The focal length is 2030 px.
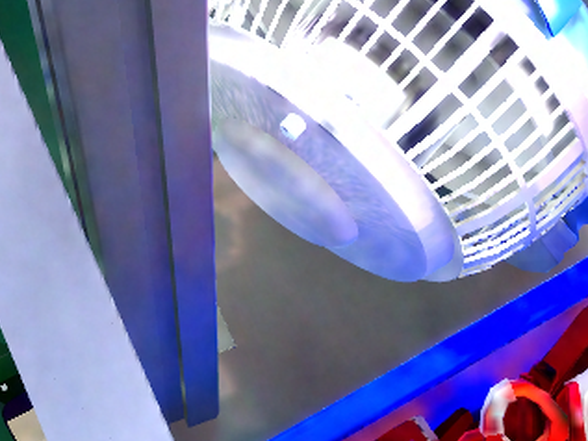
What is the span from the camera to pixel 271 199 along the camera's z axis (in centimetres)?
94.8

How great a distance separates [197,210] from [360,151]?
0.16 metres

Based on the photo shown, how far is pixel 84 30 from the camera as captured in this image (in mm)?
562

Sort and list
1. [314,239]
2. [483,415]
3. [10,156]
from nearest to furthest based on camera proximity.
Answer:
[10,156] < [483,415] < [314,239]

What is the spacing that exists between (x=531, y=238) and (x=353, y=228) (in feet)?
0.27

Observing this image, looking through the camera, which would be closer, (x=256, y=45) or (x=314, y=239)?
(x=256, y=45)

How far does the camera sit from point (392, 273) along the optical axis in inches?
37.97

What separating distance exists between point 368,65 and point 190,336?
0.15 meters

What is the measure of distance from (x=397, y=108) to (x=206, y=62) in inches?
12.17

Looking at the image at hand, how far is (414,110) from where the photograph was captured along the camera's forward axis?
0.86 m

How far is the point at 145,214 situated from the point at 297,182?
7.23 inches

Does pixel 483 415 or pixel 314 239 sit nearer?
pixel 483 415

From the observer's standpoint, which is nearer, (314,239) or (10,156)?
(10,156)

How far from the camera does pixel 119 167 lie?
66.6 centimetres

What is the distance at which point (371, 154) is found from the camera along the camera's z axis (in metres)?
0.87

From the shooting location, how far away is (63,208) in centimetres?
54.9

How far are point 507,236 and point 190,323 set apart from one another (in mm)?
156

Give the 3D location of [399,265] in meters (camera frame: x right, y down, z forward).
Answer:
(0.049, 0.021, 0.945)

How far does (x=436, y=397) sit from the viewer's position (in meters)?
0.94

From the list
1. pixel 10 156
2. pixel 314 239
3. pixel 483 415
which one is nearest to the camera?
pixel 10 156

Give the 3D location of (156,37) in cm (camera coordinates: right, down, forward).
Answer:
(-4.0, -5.3, 58.5)

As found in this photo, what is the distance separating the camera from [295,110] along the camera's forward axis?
2.875 feet

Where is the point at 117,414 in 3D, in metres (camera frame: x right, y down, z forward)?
(-0.046, 0.050, 0.531)
